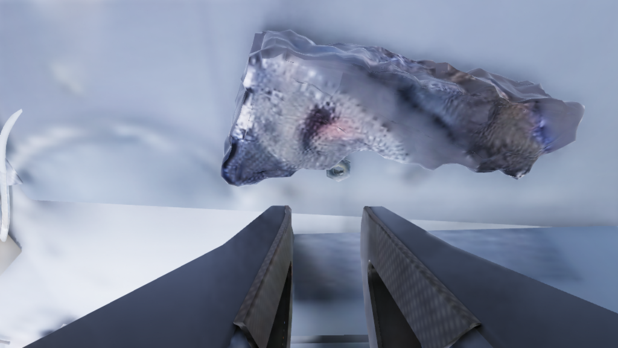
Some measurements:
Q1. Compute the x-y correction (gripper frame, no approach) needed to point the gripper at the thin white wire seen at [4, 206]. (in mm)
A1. 122 mm left, 24 mm down

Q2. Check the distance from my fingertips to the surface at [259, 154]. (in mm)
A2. 28 mm

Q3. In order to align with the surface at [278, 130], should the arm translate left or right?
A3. left

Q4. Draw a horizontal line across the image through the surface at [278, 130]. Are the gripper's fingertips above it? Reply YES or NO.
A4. NO

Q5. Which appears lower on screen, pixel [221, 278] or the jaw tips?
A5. pixel [221, 278]

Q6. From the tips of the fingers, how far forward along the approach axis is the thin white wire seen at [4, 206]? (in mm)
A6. 49 mm

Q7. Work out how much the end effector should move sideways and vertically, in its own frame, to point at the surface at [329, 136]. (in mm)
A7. 1 mm right, 17 mm up

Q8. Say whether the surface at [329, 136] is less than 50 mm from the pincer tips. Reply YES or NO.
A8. YES

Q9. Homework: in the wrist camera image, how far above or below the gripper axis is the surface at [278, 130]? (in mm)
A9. 19 mm up

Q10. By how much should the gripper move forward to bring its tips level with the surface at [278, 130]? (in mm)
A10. 18 mm

